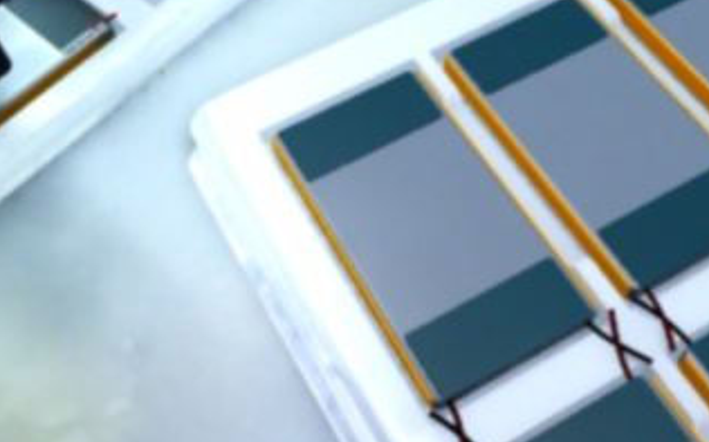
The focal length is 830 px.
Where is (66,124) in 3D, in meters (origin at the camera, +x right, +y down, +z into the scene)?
(-0.121, -0.040, 0.350)

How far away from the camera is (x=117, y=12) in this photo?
372 millimetres

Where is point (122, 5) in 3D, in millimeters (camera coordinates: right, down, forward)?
(-104, -96, 374)

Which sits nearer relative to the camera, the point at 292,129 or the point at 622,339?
the point at 622,339

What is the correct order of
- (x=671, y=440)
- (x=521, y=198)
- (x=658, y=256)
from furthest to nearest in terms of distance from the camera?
1. (x=521, y=198)
2. (x=658, y=256)
3. (x=671, y=440)

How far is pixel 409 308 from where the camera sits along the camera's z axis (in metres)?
0.273

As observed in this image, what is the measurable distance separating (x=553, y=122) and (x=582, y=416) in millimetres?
110

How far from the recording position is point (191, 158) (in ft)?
1.123

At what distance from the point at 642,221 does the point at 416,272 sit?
8.0 centimetres

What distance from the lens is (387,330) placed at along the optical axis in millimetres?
270

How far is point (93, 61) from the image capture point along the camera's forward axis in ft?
1.176

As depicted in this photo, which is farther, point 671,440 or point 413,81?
point 413,81

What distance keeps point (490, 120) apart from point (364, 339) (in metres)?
0.099

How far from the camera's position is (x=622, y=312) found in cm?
26.9

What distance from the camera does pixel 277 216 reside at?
0.974ft

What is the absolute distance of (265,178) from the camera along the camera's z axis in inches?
12.02

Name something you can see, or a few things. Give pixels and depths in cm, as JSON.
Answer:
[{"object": "battery", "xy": [615, 180], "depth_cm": 29.1}]

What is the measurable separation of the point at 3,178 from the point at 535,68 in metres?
0.217
